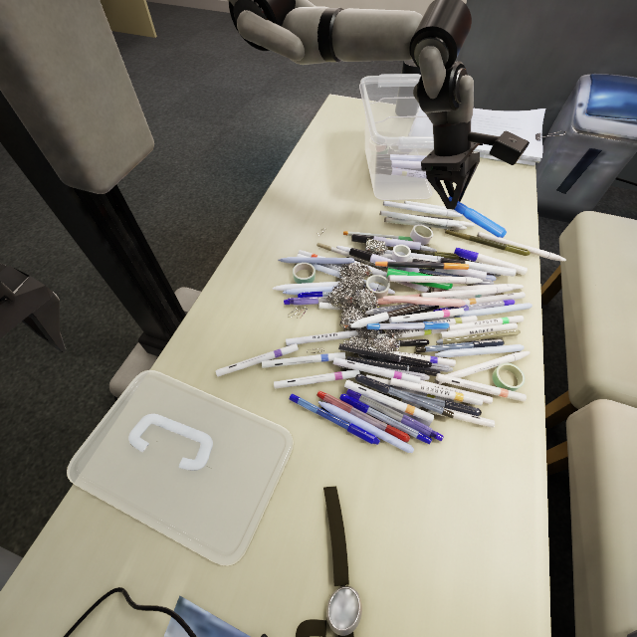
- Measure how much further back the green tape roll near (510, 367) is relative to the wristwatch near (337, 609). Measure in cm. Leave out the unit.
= 17.2
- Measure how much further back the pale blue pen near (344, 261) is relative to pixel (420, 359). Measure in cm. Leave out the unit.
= 10.8
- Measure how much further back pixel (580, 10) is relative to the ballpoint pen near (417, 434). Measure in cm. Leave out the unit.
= 106.3
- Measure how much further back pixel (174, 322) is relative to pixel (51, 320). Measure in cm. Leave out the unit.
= 86.1
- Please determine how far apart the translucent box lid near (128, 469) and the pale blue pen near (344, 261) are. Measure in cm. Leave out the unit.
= 47.7
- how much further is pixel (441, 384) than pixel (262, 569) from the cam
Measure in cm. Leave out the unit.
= 13.6
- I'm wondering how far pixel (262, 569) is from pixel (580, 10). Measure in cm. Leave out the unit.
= 235.8
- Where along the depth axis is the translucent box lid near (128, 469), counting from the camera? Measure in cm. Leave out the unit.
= 49.0
